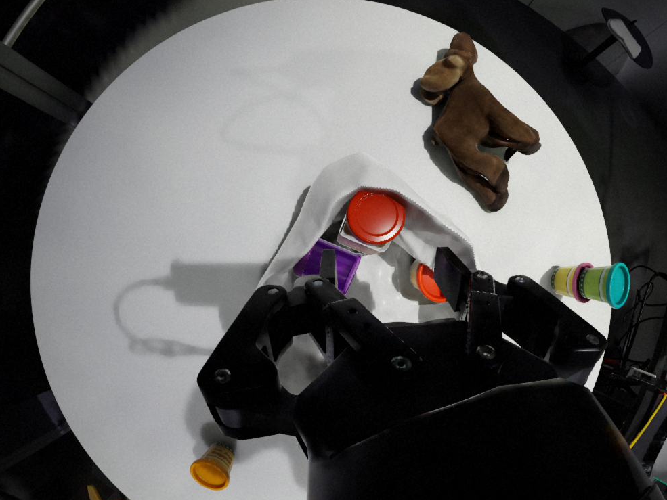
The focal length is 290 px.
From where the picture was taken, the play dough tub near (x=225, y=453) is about 0.286 m away.
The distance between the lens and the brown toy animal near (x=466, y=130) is 0.277 m.
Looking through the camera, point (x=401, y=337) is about 0.089 m away.
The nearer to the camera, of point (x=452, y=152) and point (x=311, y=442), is point (x=311, y=442).
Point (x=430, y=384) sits 0.070 m from the camera.
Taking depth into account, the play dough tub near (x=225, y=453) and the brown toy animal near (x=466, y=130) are 0.483 m apart.
